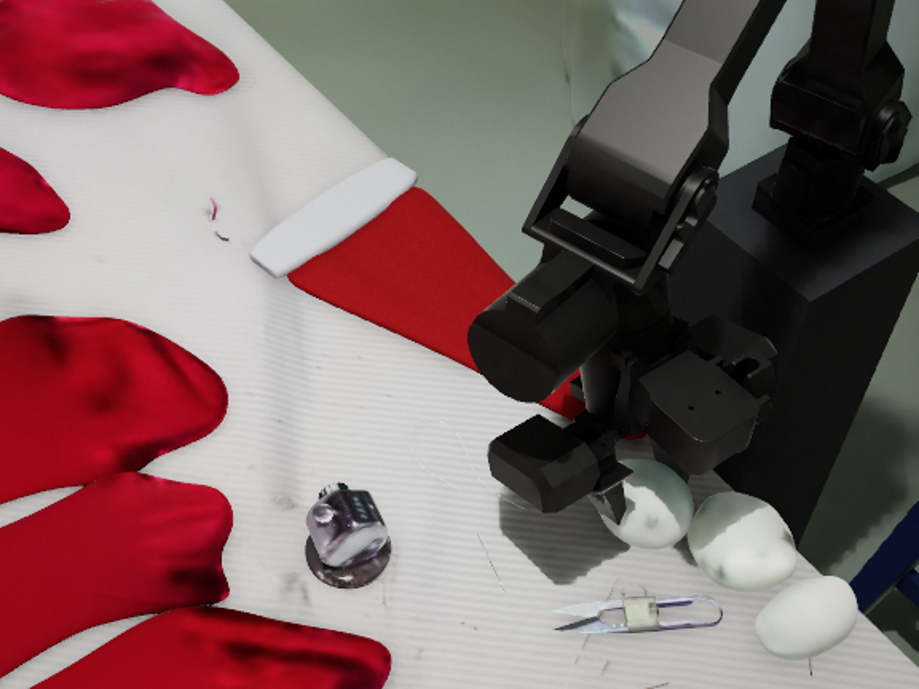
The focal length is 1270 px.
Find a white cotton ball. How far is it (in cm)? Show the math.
Location: (812, 608)
Endpoints: (762, 646), (853, 591)
Span in pixels = √((853 - 762)² + (646 - 591)²) = 106 px
Actual span ≈ 6.1 cm
Depth = focal length × actual span / span in pixels = 1270 × 6.1 / 106 = 73.1 cm
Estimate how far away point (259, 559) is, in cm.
83.5
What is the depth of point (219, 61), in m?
1.17
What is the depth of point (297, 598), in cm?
81.1
